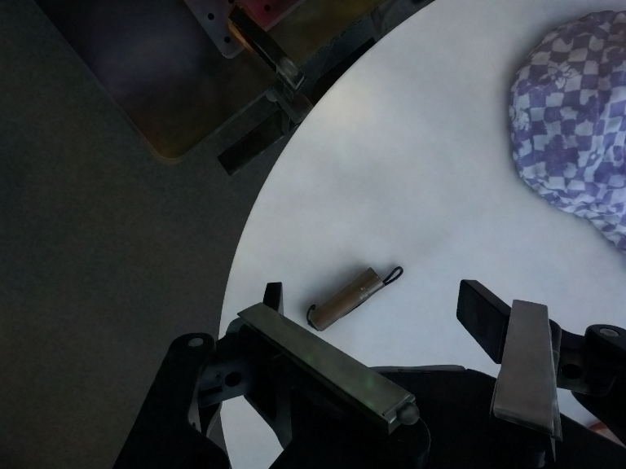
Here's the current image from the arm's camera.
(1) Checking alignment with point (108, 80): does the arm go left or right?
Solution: Left.
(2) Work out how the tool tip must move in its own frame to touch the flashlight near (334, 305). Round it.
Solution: Left by 0 cm, down by 10 cm and forward by 17 cm.
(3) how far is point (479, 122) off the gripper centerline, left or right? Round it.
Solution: Right by 17 cm.
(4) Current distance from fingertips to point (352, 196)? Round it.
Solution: About 21 cm.
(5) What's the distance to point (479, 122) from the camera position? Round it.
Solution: About 37 cm.
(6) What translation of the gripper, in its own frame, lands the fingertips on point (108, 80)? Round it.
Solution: Left by 23 cm, up by 14 cm and forward by 21 cm.
